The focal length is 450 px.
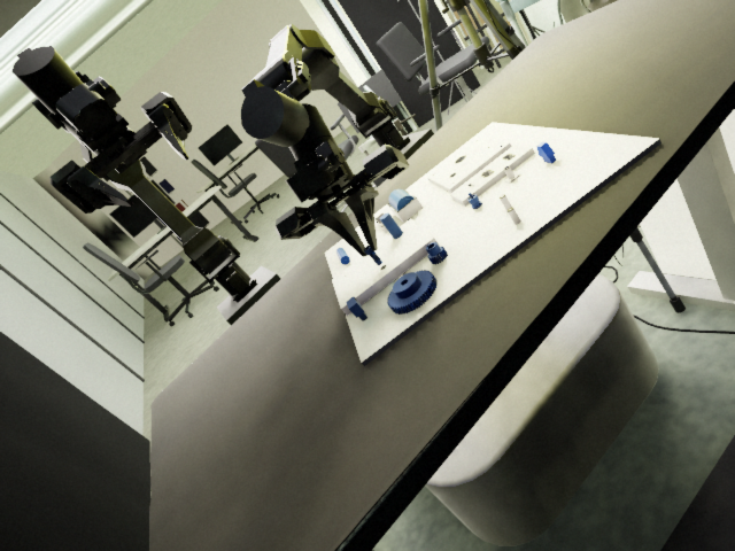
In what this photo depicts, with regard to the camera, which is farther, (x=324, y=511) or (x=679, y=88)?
(x=679, y=88)

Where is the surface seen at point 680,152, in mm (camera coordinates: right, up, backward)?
(306, 121, -441)

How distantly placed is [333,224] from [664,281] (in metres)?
1.042

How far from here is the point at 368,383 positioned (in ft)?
1.505

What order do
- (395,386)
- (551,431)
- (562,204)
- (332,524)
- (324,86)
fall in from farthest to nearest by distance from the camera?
(551,431) > (324,86) > (562,204) > (395,386) > (332,524)

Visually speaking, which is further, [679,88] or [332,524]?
[679,88]

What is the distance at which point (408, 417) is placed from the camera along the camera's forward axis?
1.271 ft

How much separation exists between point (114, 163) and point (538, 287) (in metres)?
0.546

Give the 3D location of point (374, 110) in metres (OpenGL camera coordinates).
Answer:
(0.017, 0.367, -1.003)

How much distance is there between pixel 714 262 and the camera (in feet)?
3.511

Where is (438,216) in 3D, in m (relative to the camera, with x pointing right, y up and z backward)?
(0.101, 0.085, -0.646)

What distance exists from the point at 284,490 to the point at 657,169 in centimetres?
46.5

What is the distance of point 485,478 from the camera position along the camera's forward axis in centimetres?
87.3

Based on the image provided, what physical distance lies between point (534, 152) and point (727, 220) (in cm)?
65.8

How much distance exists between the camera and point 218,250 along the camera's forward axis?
3.003 ft

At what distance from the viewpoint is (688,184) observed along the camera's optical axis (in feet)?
3.188

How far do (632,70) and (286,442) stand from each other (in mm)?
666

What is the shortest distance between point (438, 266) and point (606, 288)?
0.671 m

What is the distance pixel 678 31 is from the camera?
2.077 ft

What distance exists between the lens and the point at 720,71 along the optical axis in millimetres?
492

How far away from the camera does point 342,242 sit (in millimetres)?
814

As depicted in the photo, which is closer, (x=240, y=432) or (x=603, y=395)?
(x=240, y=432)

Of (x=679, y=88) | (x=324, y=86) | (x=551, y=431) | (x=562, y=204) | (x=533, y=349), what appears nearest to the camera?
(x=533, y=349)
